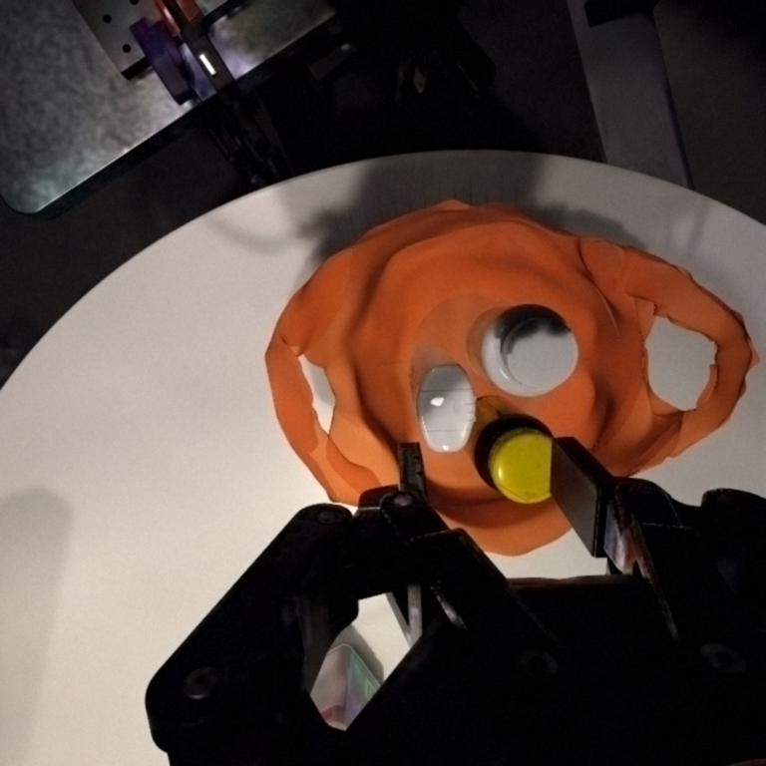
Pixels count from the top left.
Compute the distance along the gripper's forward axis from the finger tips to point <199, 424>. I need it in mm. 199 millimeters
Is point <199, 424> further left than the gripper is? yes
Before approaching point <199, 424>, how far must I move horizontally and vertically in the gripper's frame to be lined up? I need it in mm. left 174 millimeters, then down 58 millimeters
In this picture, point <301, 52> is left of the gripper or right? left
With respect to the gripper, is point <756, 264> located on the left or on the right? right
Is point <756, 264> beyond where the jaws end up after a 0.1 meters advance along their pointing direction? yes
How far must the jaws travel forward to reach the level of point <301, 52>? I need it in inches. 12.7 inches
